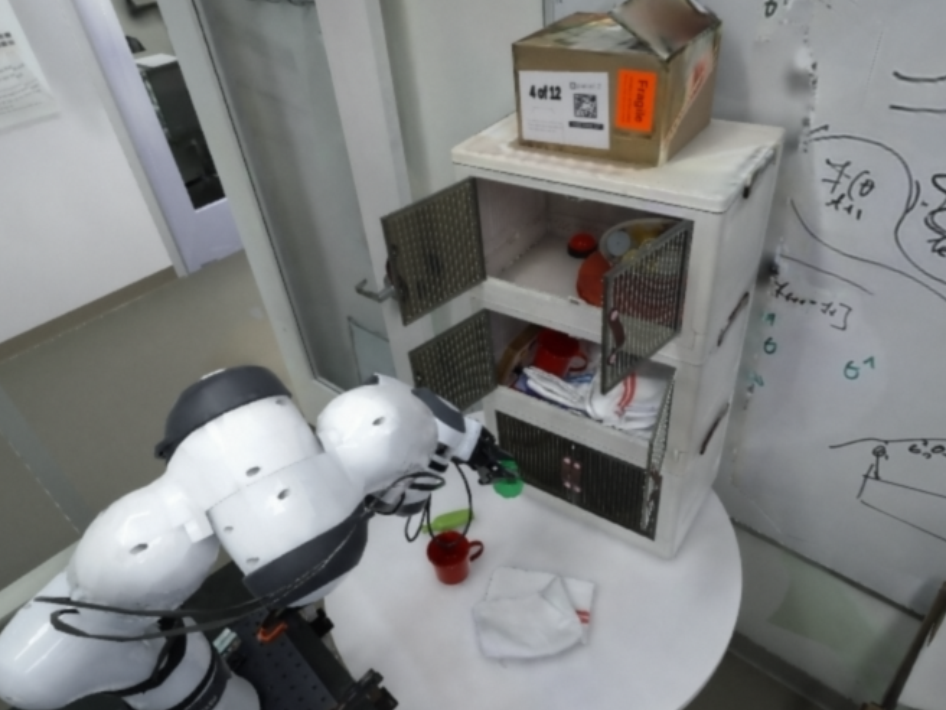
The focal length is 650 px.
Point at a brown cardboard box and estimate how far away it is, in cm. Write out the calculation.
Position in the image: (629, 113)
Edge pixels: (512, 51), (716, 76)
Span in the image = √((716 - 512)² + (76 - 51)²) = 206 px
True span ≈ 32.6 cm
Distance = focal length · true span / span in the image = 650 · 32.6 / 206 = 102.9 cm
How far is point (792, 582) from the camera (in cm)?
167.7
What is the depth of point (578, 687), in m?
1.214
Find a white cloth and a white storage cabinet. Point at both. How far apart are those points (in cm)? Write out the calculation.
White cloth: pixel (518, 599), depth ≈ 134.7 cm
White storage cabinet: pixel (616, 492), depth ≈ 137.9 cm
Offset in the image plane ≈ 29.9 cm
Depth offset = 137.9 - 134.7 = 3.2 cm
Distance = √(offset in the image plane² + depth offset²) = √(29.9² + 3.2²) = 30.1 cm
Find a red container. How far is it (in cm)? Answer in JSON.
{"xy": [449, 562], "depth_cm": 144.5}
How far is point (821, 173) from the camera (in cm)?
109.1
